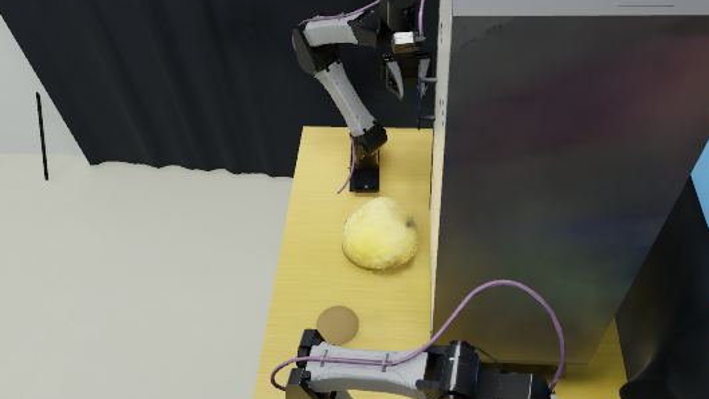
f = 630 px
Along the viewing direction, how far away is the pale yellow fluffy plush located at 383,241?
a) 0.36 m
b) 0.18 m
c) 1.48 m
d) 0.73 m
c
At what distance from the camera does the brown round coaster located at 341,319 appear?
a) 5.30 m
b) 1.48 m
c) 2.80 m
b
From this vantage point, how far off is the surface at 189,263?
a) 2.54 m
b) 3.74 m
a
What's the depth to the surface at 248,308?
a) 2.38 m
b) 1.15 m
a
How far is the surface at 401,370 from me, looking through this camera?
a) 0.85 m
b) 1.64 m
a
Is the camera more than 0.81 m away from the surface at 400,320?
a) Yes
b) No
a
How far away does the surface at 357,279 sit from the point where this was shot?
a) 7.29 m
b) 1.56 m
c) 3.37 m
b
